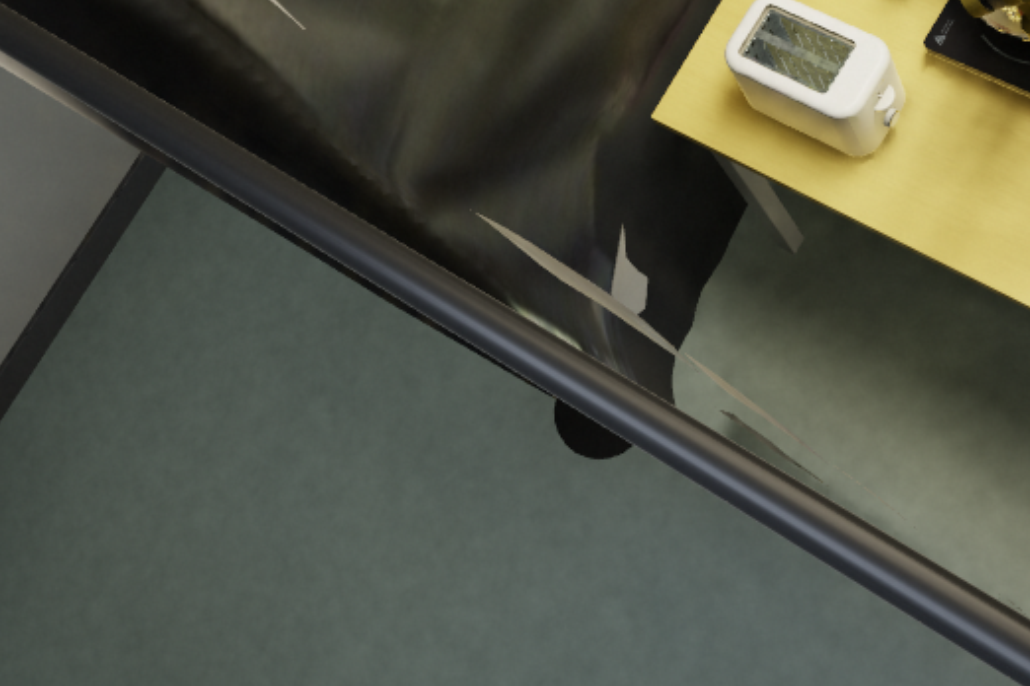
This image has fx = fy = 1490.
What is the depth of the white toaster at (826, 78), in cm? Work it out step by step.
Real size: about 26.5 cm
Opposite edges: (732, 33), (899, 113)
Size in the image = sqrt((899 - 732)^2 + (113 - 33)^2) = 185 px
Depth = focal length * real size / size in the image = 1490 * 26.5 / 185 = 213.4 cm
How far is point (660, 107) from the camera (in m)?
2.323
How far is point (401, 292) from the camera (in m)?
0.711
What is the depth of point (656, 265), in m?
2.707
